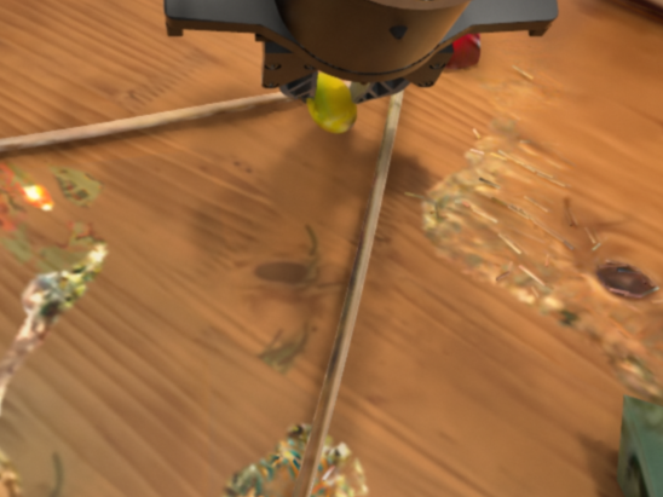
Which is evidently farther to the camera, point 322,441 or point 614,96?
point 614,96

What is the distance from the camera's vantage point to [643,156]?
15.98 inches

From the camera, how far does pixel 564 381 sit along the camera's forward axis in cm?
31.7

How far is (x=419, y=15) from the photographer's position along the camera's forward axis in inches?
9.29

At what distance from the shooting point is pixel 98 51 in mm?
427

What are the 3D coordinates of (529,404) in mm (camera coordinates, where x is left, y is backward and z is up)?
(-76, -309, -60)

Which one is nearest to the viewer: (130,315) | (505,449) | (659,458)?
(659,458)

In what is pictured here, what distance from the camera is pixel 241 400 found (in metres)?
0.301

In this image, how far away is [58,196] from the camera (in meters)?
0.359

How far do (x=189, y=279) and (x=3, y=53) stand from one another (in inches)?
7.22

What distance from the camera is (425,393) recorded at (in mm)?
309

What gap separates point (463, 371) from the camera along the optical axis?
31.6cm

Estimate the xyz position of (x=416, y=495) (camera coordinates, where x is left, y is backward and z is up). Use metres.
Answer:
(-0.030, -0.282, -0.087)

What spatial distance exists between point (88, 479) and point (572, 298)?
20.7 centimetres

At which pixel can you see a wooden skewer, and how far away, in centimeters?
[103,129], 37.9 centimeters

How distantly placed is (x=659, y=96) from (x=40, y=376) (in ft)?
1.131

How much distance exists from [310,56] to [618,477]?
0.185 m

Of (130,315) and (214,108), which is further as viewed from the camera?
(214,108)
